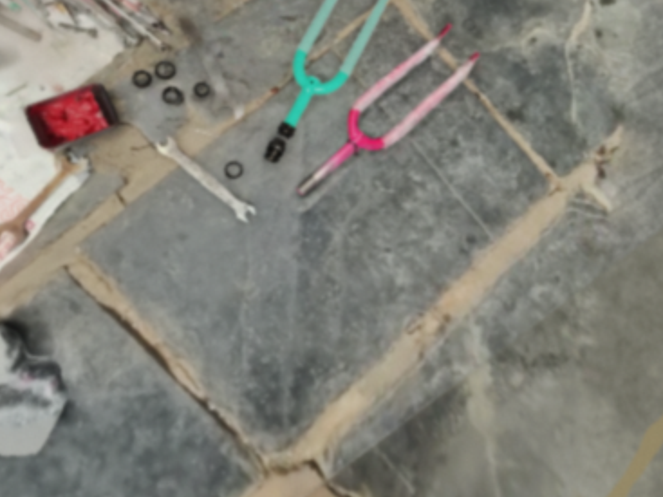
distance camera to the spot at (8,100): 1.81 m
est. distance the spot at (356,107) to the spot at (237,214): 0.35 m
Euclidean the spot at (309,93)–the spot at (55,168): 0.54 m
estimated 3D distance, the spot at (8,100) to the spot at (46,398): 0.60 m
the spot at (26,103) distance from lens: 1.82 m
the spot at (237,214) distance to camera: 1.83 m
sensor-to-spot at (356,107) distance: 1.88 m
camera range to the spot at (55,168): 1.81 m
